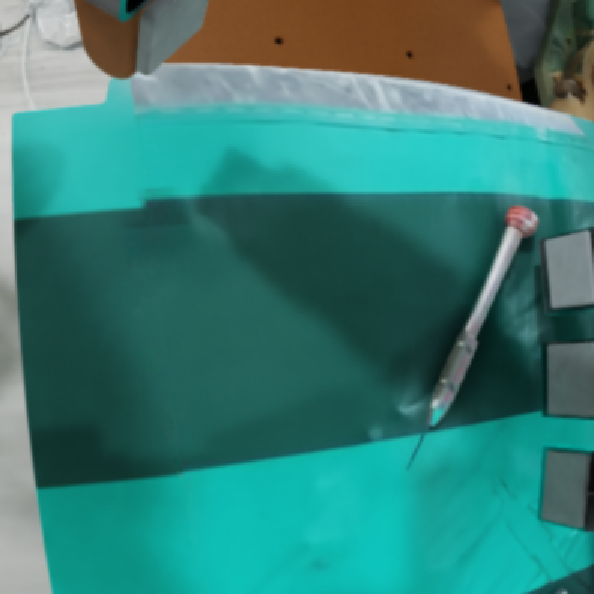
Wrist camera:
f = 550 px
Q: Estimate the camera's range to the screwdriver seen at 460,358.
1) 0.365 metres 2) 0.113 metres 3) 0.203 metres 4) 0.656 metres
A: 3
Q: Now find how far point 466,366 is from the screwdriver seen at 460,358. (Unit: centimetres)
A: 0.4 centimetres
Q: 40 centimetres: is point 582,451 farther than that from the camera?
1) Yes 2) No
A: 2
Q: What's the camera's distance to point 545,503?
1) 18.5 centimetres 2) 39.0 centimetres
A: 1
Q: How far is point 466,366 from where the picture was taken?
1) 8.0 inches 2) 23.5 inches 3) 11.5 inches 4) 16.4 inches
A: 1
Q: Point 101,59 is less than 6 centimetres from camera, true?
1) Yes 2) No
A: 2
